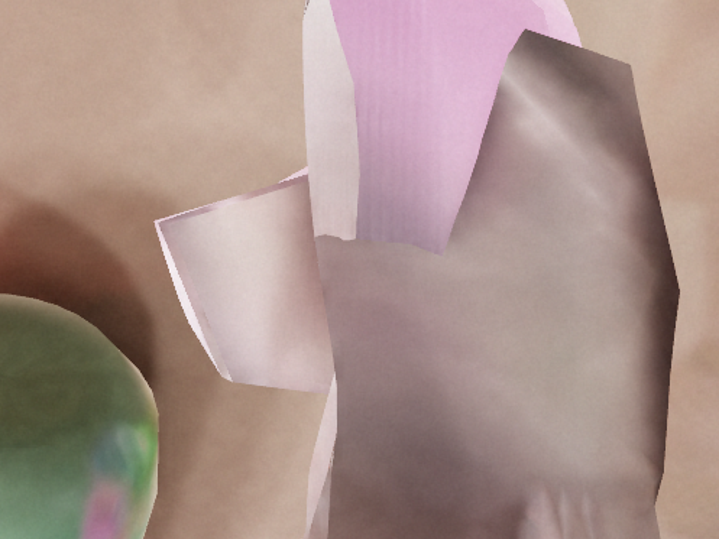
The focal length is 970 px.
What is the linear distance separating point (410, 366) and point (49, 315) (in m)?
0.211

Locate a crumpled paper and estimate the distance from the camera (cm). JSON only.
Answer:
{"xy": [444, 110], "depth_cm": 5.3}

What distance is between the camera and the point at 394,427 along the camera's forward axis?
6.2cm

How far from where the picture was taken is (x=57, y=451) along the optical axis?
0.716 feet

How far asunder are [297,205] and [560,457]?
0.110 ft

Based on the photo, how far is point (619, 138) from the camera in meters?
0.059

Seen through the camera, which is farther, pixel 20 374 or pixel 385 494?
pixel 20 374

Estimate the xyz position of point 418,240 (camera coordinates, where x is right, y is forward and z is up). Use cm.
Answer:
(0.4, 5.7, 0.2)

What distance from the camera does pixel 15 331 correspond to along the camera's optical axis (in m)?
0.246

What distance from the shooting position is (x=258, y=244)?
0.084 m

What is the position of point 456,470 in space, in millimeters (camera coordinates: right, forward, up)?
(6, 61, -13)

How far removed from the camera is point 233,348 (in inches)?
3.52

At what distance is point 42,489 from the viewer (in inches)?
8.50

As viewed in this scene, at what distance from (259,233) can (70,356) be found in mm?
176

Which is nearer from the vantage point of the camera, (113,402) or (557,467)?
(557,467)

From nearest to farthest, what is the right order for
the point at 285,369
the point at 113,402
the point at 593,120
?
the point at 593,120, the point at 285,369, the point at 113,402

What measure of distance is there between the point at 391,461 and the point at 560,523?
0.037 feet

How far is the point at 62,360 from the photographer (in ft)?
0.799
